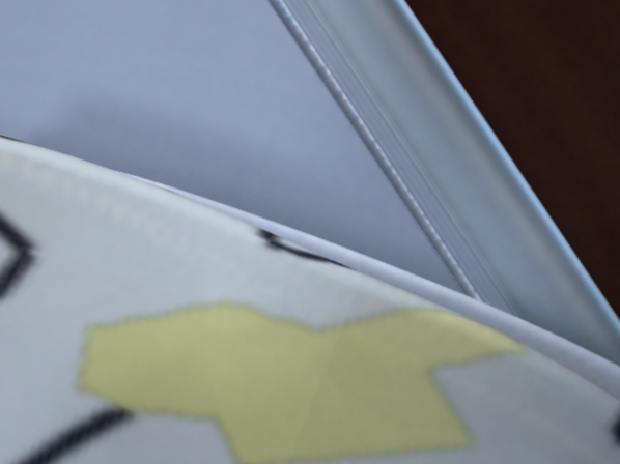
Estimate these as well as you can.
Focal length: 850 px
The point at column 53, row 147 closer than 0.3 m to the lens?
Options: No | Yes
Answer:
Yes
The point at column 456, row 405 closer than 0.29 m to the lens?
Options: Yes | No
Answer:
Yes
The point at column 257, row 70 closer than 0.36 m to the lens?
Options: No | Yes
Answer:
Yes
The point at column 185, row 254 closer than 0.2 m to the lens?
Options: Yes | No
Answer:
Yes
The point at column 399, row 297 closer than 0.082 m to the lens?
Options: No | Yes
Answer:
No
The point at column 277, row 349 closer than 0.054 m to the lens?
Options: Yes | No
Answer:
No
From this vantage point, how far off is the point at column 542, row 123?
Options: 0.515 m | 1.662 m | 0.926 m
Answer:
0.926 m
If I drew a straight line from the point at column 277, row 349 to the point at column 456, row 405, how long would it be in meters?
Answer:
0.026 m.
